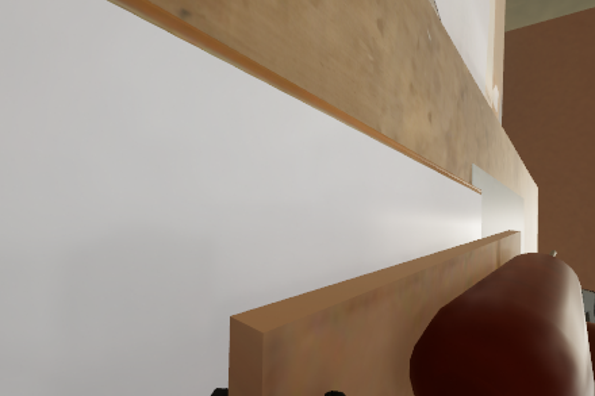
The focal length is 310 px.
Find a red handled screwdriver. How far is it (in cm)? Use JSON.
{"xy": [503, 337], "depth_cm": 10.1}
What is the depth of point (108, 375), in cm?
9.7
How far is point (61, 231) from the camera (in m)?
0.089
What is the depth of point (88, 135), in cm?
9.4
